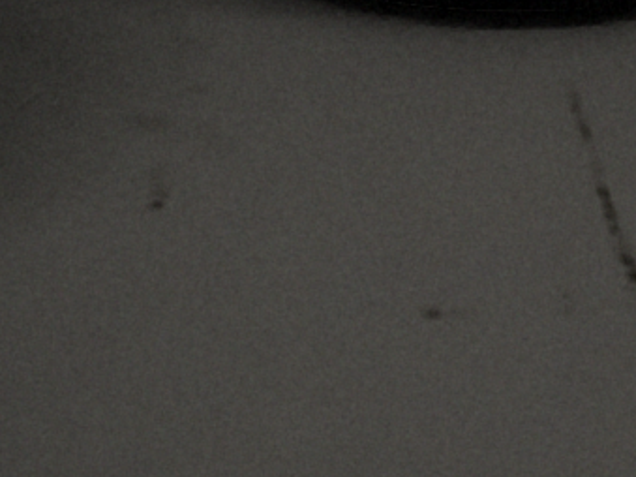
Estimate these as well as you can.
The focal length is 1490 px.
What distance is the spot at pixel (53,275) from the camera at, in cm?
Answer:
22 cm
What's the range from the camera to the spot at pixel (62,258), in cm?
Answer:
22 cm
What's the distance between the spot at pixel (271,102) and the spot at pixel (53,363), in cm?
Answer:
8 cm
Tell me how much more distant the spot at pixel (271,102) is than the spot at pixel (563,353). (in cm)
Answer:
6 cm
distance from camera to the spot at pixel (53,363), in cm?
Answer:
20 cm
